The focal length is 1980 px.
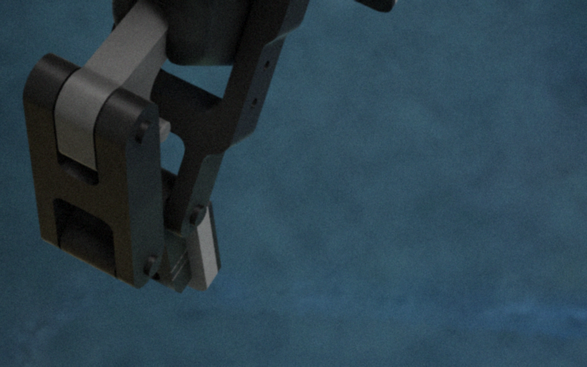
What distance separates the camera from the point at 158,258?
0.42 metres

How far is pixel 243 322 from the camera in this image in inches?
25.83

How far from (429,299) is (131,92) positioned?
28.9 centimetres

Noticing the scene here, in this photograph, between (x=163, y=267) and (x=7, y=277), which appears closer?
(x=163, y=267)

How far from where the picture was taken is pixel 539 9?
719mm

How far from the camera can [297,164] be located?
687 mm

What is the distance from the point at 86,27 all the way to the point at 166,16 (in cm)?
32.6

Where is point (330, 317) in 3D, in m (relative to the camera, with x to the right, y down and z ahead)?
(0.012, 0.044, 0.656)

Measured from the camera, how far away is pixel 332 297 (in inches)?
25.99

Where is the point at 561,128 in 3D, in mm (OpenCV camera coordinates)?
(94, -19, 692)

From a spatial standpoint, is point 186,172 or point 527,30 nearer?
point 186,172

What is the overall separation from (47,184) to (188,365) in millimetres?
246

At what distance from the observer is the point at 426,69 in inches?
27.81

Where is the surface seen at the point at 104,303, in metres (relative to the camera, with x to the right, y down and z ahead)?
(-0.063, 0.040, 0.661)

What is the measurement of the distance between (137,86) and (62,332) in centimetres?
27.3

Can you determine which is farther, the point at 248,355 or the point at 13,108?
the point at 13,108

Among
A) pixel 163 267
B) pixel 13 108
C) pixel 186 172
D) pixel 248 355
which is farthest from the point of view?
pixel 13 108

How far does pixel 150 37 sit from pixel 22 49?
1.079 feet

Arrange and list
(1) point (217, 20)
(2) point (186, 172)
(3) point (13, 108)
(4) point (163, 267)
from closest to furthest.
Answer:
(1) point (217, 20) < (2) point (186, 172) < (4) point (163, 267) < (3) point (13, 108)

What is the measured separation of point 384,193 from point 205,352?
85 millimetres

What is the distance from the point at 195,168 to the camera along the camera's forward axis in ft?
1.40

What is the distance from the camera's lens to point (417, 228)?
673 mm

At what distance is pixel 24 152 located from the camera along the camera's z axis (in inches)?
27.26
